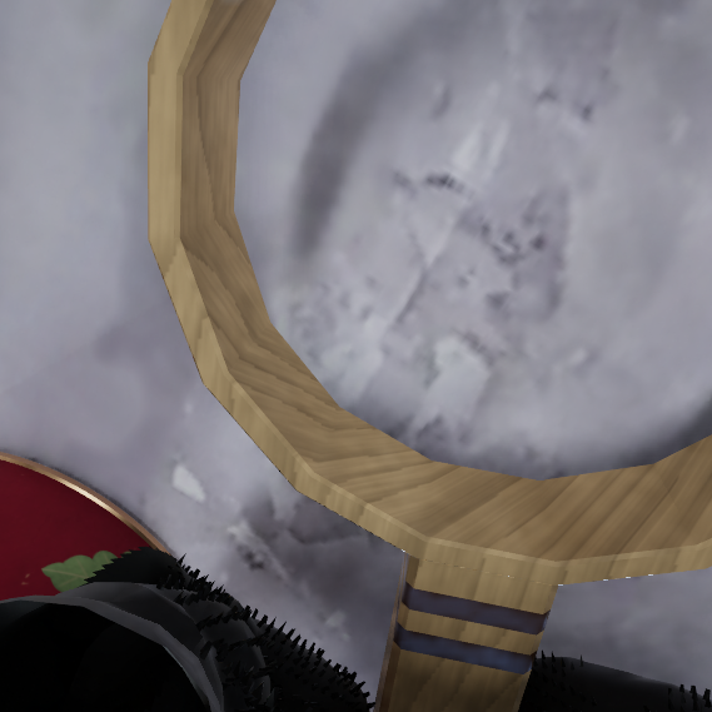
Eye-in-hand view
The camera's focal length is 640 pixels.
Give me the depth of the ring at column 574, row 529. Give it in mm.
Roughly 69 millimetres
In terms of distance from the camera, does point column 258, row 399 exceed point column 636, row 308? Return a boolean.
False
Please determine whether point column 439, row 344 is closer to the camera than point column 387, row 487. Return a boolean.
False
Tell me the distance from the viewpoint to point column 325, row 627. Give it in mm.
Roughly 128 millimetres
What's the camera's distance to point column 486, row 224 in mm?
Roughly 93 millimetres
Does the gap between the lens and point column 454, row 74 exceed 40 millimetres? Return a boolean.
True
